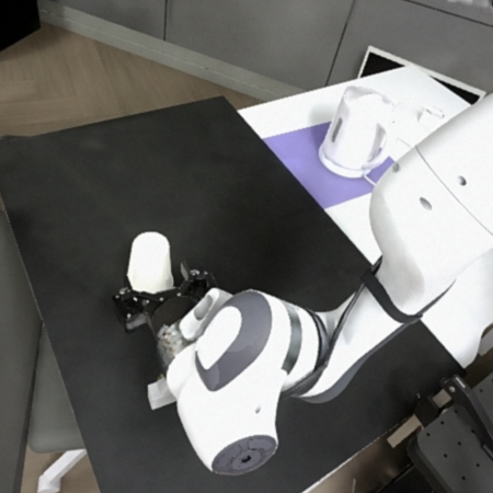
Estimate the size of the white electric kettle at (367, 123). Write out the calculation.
Actual size ~ 19.3 cm
Endpoints: (349, 169), (380, 92)
Size in pixels = sqrt((380 - 349)**2 + (169 - 92)**2) = 83 px
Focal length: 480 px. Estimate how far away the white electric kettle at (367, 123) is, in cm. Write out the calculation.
Distance from the camera = focal length * actual size / size in pixels = 480 * 19.3 / 83 = 111.6 cm
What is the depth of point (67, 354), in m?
0.75
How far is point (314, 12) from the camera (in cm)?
221.8
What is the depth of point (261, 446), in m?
0.47
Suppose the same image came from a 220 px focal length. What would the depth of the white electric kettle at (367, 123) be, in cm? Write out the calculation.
Distance from the camera = focal length * actual size / size in pixels = 220 * 19.3 / 83 = 51.2 cm
